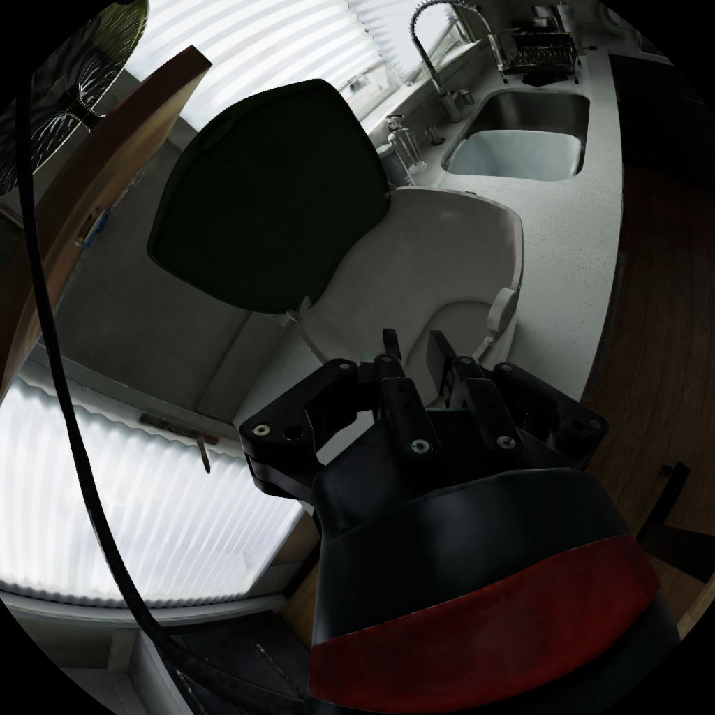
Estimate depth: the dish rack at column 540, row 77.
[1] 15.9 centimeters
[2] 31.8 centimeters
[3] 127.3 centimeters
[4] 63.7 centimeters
[4]
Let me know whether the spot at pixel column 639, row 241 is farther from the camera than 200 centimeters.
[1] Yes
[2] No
[2]
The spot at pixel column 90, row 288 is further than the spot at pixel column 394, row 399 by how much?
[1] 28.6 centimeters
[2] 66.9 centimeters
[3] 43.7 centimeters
[1]
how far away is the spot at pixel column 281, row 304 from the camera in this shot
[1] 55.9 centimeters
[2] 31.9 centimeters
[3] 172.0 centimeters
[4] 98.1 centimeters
[2]
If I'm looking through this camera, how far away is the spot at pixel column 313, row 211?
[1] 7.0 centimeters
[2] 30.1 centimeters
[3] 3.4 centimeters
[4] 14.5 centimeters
[2]
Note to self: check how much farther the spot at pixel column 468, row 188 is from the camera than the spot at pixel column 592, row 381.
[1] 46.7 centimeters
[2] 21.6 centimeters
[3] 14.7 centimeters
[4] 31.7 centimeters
[2]
